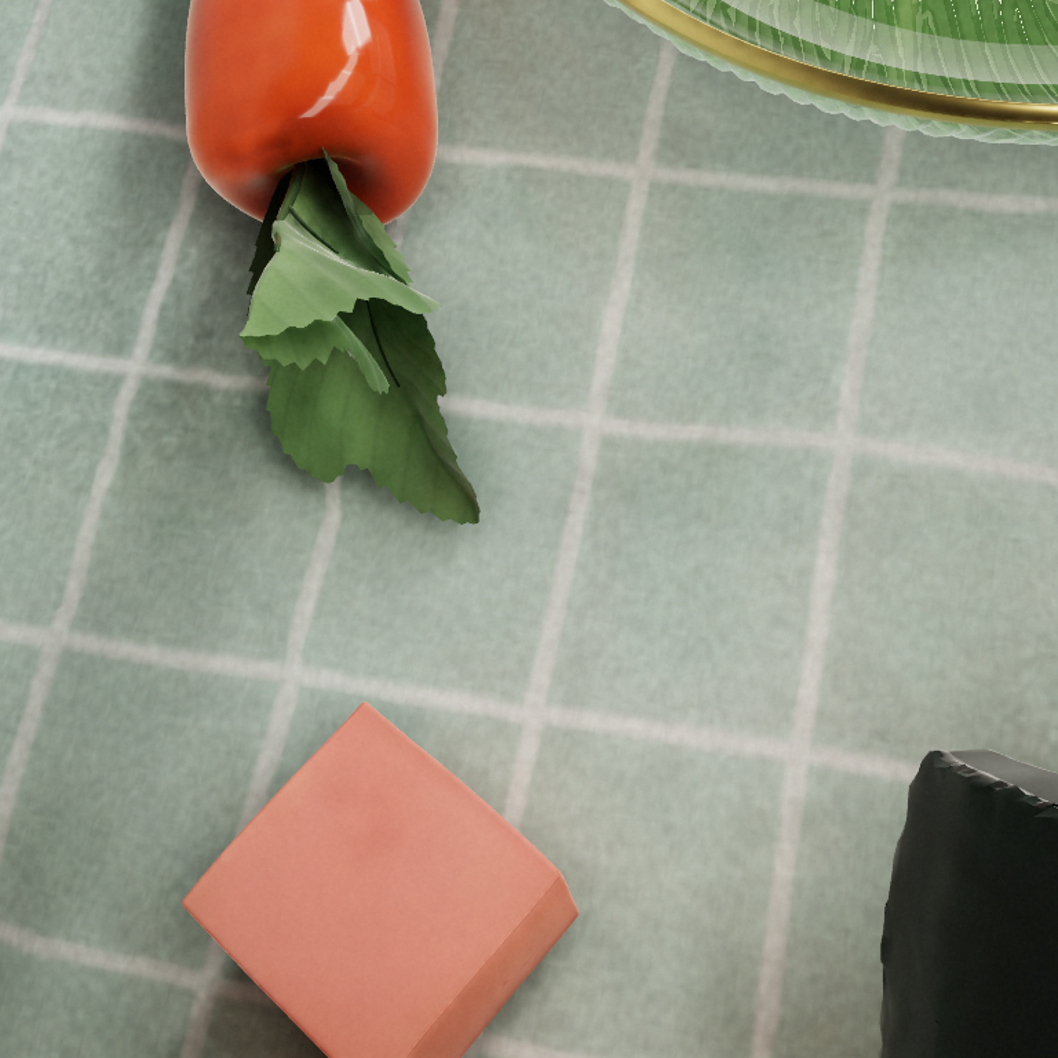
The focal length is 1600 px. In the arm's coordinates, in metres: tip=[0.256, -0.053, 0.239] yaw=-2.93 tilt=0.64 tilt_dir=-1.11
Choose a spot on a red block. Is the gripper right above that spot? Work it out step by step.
Red block: at (362, 858)
Where the gripper would land: (583, 1050)
Error right in the image ≈ -0.024 m
Error up in the image ≈ 0.022 m
Image right, in the arm's axes = (cos(yaw), sin(yaw)) = (cos(-2.93), sin(-2.93)) = (-0.978, -0.210)
Image up, in the arm's axes = (-sin(yaw), cos(yaw)) = (0.210, -0.978)
Move = error right × image right + error up × image up = -0.024 × (-0.978, -0.210) + 0.022 × (0.210, -0.978) = (0.028, -0.016) m
New position = tip + move = (0.256, -0.053) + (0.028, -0.016) = (0.284, -0.069) m
Length of the move = √(0.028² + (-0.016)²) = 0.032 m
Lined up (within 0.02 m)? 0.032 ≥ 0.02, so no
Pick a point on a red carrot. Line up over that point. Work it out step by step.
Red carrot: at (288, 128)
Where the gripper would land: (583, 1050)
Error right in the image ≈ -0.037 m
Error up in the image ≈ 0.132 m
Image right, in the arm's axes = (cos(yaw), sin(yaw)) = (cos(-2.93), sin(-2.93)) = (-0.978, -0.210)
Image up, in the arm's axes = (-sin(yaw), cos(yaw)) = (0.210, -0.978)
Move = error right × image right + error up × image up = -0.037 × (-0.978, -0.210) + 0.132 × (0.210, -0.978) = (0.064, -0.121) m
New position = tip + move = (0.256, -0.053) + (0.064, -0.121) = (0.320, -0.174) m
Length of the move = √(0.064² + (-0.121)²) = 0.137 m
Lined up before the move (within 0.02 m)? 0.137 ≥ 0.02, so no
